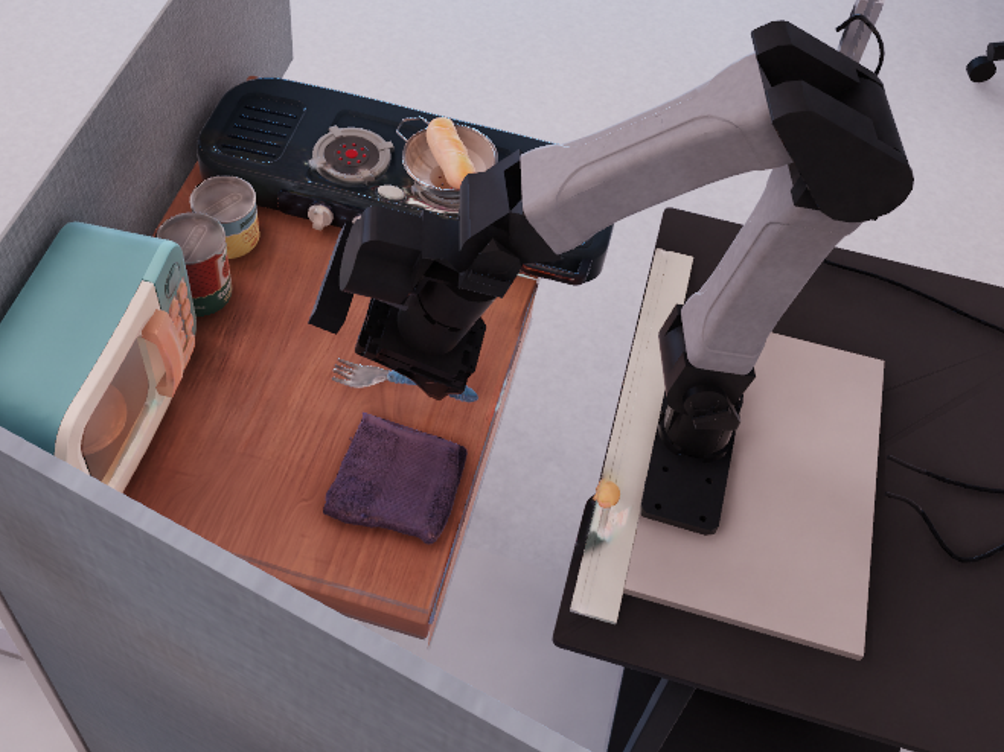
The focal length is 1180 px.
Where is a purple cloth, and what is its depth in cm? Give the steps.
Pixel: (393, 483)
Endpoints: (341, 463), (453, 499)
Apparent span = sqrt((453 - 341)^2 + (499 - 463)^2) = 118 px
True span ≈ 10.6 cm
Distance = focal length * true span / apparent span = 1180 * 10.6 / 118 = 106.0 cm
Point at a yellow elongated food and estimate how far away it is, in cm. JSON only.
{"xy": [444, 152], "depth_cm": 119.0}
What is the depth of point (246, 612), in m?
0.821
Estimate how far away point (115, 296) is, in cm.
98.4
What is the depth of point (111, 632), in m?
1.039
